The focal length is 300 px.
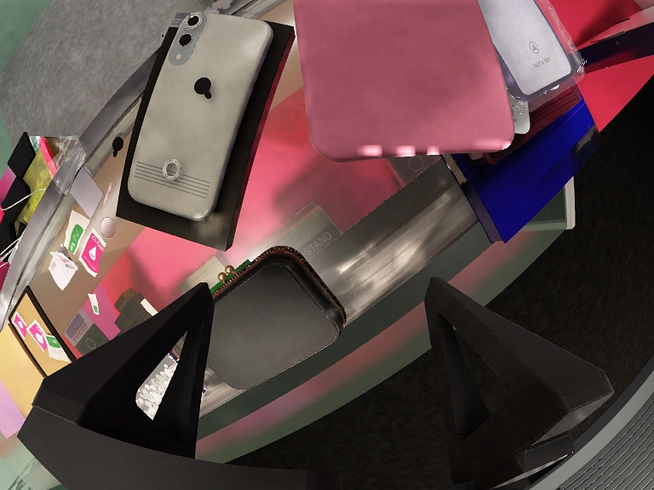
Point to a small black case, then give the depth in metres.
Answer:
(296, 314), 0.195 metres

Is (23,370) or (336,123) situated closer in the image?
(336,123)

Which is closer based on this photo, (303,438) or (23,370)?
(23,370)

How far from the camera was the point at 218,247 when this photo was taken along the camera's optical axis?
0.665 ft

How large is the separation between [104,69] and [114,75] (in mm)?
100

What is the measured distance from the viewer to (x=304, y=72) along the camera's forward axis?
94 mm

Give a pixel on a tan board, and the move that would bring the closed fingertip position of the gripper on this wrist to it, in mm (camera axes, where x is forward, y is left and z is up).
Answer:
(43,361), offset (125, 361, -131)

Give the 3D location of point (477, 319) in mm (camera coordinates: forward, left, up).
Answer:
(76, -43, -21)

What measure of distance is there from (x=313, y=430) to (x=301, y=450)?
0.225m

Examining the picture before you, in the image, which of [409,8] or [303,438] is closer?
[409,8]

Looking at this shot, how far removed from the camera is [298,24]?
0.090 metres

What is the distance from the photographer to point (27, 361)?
0.785 feet

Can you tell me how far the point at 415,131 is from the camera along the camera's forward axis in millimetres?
97

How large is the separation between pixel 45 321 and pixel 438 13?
43.5cm

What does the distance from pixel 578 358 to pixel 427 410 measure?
1.885m

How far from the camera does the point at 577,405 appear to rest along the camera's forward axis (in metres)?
0.038

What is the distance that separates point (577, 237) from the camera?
1367mm

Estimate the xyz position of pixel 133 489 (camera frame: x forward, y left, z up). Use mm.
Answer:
(32, 34, -42)

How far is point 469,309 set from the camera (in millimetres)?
82

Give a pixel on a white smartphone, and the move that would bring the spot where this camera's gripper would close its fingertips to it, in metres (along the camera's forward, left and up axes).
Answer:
[210, 53], offset (0.049, 0.076, 0.150)
